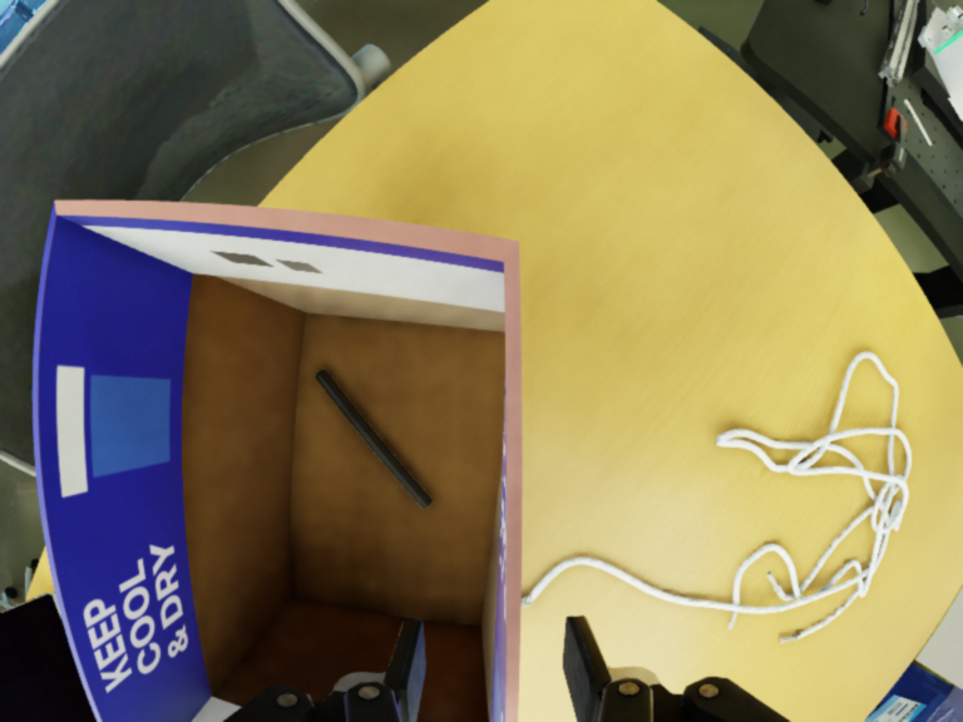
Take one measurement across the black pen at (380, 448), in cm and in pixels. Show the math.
True size ≈ 12.2 cm
Edges: (317, 372), (428, 506)
Size in the image = √((428 - 317)² + (506 - 372)²) = 174 px
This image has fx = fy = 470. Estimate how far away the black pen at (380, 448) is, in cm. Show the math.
Distance = focal length × true size / size in the image = 470 × 12.2 / 174 = 33.0 cm
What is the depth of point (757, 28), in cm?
31.6
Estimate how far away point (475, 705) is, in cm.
22.4
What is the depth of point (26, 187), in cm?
21.4
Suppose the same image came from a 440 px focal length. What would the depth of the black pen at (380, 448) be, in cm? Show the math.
Distance = focal length × true size / size in the image = 440 × 12.2 / 174 = 30.9 cm
